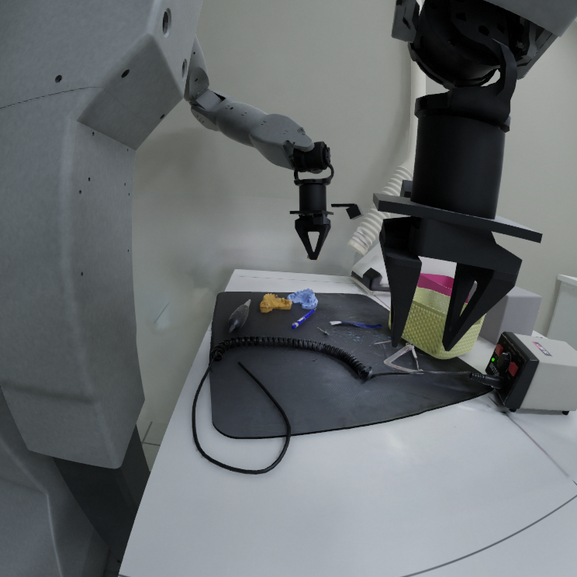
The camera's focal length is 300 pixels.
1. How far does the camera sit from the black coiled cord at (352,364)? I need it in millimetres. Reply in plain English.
In camera coordinates, the black coiled cord at (352,364) has a depth of 403 mm.
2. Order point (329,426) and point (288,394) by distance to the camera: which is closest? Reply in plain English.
Between point (329,426) and point (288,394), the one that comes first in depth is point (329,426).
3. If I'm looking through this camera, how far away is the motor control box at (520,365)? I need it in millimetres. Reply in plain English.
Along the camera's viewing axis, the motor control box at (520,365) is 291 mm out.
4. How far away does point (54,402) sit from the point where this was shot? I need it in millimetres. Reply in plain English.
In camera coordinates, point (54,402) has a depth of 247 mm.
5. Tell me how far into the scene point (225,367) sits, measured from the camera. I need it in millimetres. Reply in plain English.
The distance from the camera to point (225,367) is 389 mm.
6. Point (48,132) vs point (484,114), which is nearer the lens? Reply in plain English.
Depth-wise, of point (48,132) and point (484,114), the nearer is point (484,114).
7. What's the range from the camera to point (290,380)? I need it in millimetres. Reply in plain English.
In this image, the depth of point (290,380) is roughly 372 mm.
